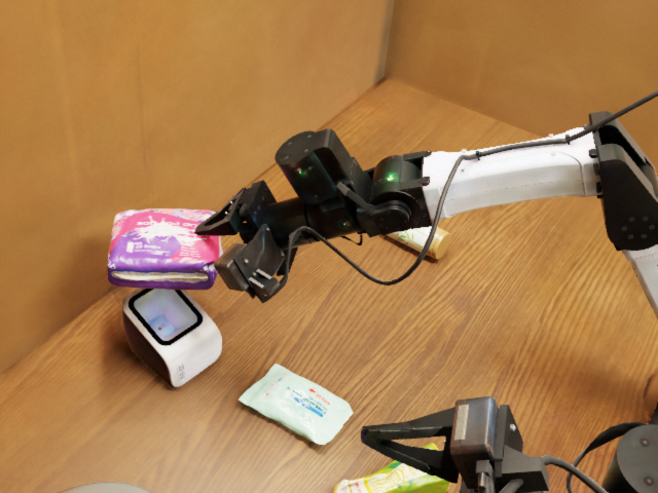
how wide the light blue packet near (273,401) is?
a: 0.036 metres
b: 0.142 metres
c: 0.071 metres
c
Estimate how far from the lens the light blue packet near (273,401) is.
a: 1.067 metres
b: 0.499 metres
a
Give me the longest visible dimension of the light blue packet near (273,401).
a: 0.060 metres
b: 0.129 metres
b
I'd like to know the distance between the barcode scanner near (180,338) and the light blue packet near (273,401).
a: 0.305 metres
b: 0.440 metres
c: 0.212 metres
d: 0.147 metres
d
